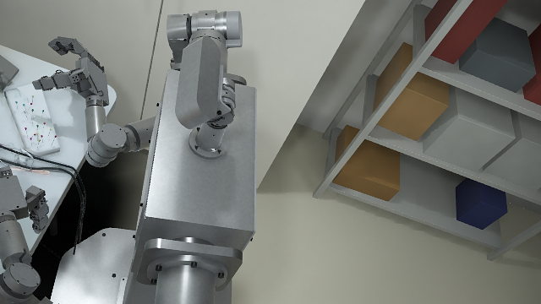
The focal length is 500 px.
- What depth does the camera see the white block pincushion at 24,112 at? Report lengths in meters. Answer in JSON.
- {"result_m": 1.31}
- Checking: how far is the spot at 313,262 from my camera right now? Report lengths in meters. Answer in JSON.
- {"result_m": 2.29}
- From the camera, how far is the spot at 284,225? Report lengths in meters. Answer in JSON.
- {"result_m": 2.36}
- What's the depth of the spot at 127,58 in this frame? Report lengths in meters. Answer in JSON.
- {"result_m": 1.88}
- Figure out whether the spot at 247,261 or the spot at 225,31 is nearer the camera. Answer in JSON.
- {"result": "spot at 225,31"}
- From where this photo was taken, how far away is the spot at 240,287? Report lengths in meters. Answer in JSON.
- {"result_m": 2.11}
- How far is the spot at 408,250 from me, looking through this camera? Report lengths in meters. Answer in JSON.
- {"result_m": 2.50}
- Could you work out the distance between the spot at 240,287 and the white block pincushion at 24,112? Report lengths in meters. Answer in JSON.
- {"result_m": 1.17}
